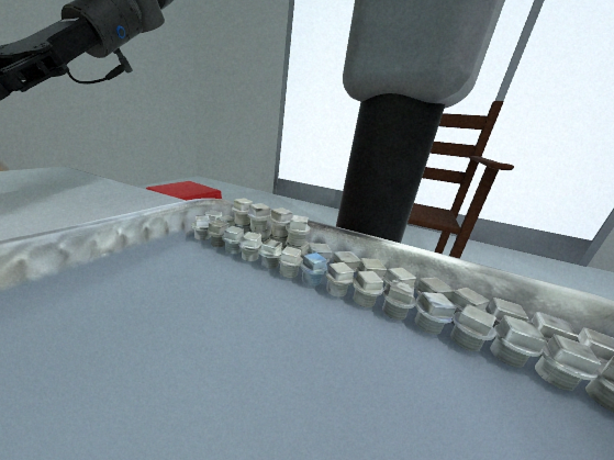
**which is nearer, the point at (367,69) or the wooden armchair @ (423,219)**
the point at (367,69)

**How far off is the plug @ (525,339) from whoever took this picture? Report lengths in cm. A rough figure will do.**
19 cm

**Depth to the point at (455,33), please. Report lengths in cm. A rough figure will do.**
32 cm

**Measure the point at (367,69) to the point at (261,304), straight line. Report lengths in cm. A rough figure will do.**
37 cm

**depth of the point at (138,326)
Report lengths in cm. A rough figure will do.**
16 cm

